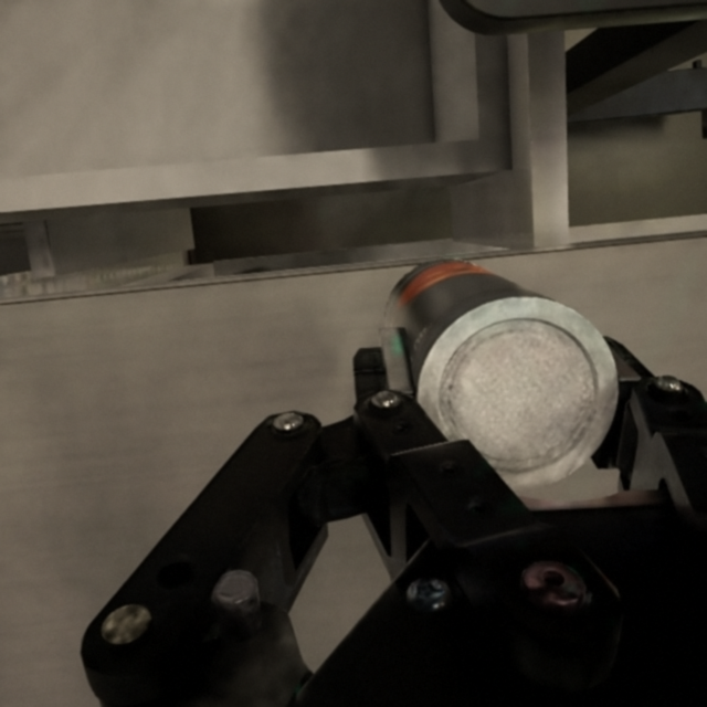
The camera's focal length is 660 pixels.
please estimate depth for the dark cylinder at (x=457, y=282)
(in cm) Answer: Roughly 15.9 centimeters.
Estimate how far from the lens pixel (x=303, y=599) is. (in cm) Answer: 29.2 centimeters, roughly.
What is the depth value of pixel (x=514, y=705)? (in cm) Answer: Roughly 6.8 centimeters.
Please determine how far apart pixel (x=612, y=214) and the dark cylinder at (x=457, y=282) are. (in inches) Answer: Roughly 44.8 inches in a straight line.
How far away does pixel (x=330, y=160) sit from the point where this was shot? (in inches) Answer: It's roughly 12.8 inches from the lens.
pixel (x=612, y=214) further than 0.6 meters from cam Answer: Yep
